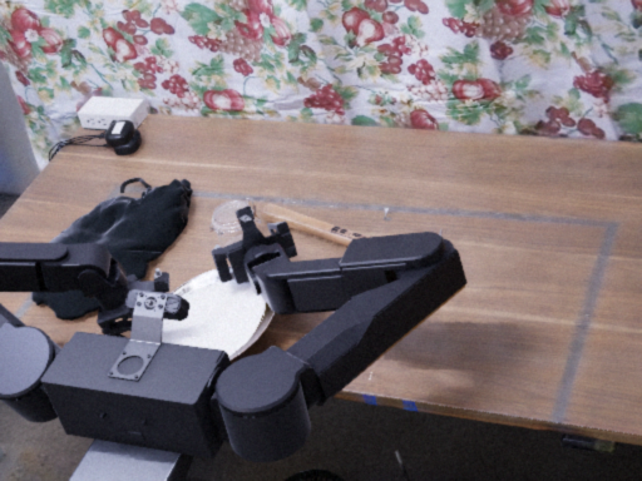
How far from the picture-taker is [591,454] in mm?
2948

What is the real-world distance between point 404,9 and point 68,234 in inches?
31.35

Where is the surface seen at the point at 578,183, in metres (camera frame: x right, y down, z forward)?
(0.487, -0.108, 2.345)

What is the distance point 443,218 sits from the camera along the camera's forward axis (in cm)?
234.0

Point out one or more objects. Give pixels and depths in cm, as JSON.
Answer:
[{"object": "black adapter", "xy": [115, 133], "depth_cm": 269.1}, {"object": "white power strip box", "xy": [89, 114], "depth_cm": 280.0}]

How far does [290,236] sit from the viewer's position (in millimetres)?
2226

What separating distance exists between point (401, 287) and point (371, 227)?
0.488 m

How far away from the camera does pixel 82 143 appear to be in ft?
9.166

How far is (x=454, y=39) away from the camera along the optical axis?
240.3 cm

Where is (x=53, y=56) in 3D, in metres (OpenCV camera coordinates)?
(-0.612, -0.420, 2.833)

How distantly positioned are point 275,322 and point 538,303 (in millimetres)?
462

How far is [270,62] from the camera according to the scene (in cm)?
261.3

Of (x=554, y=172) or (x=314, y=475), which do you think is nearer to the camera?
(x=554, y=172)

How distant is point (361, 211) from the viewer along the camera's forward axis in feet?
7.893

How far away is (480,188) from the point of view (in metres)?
2.390

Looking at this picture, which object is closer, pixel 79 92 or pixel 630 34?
pixel 630 34

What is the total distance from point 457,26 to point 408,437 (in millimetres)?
1153
